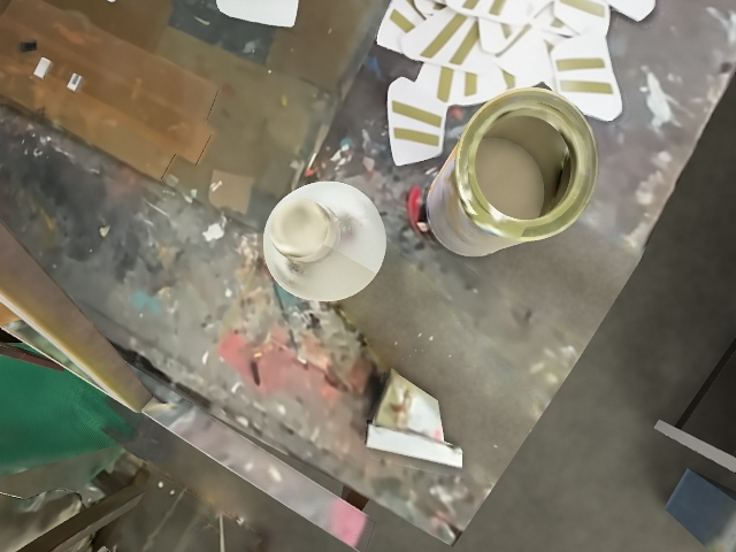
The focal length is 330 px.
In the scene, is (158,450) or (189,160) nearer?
(189,160)

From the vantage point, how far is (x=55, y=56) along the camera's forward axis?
0.42 m

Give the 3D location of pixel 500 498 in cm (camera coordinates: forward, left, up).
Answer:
(118.3, -47.7, -79.9)

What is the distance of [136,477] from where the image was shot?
126.6cm

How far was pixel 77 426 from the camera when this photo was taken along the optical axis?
104.8cm

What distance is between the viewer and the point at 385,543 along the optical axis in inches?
47.42

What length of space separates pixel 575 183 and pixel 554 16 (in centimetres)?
26.6

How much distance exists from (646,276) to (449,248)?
1187 millimetres

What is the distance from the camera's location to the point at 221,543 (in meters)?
1.24

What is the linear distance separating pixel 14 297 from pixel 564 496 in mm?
1537

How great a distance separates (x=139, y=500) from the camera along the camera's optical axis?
1263mm

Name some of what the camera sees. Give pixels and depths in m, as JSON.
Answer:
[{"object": "open paint can", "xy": [514, 153], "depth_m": 0.325}, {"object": "scraper", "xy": [412, 430], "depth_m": 0.378}]

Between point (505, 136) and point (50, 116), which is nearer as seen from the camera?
point (505, 136)

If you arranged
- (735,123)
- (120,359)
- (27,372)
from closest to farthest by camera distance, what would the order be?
1. (120,359)
2. (27,372)
3. (735,123)

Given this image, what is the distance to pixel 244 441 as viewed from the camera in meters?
0.40

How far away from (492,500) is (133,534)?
1.36 metres

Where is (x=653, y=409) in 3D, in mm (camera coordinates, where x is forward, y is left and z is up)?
(1156, -1004, -470)

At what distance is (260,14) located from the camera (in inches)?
15.92
